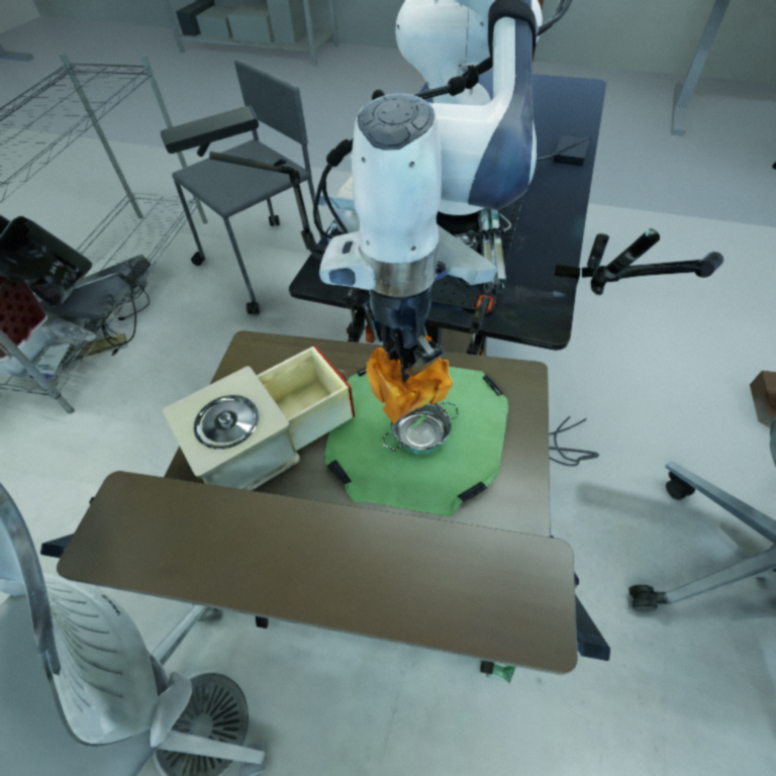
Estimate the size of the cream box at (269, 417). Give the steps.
Physical size ~ 27.3 cm
Endpoints: (187, 459), (347, 378)
Apparent size = sqrt((347 - 187)**2 + (459 - 378)**2) = 179 px
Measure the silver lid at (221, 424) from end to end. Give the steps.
Physical size ~ 9.8 cm
Endpoints: (196, 437), (256, 407)
Apparent size = sqrt((256 - 196)**2 + (437 - 407)**2) = 67 px
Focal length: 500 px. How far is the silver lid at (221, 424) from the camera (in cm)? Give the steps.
Distance = focal length * physical size / apparent size = 500 * 9.8 / 67 = 73.1 cm
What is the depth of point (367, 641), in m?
1.31
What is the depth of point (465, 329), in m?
1.01
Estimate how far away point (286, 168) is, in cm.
100.7
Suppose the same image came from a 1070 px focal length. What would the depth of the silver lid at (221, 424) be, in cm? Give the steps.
Distance = focal length * physical size / apparent size = 1070 * 9.8 / 67 = 156.5 cm
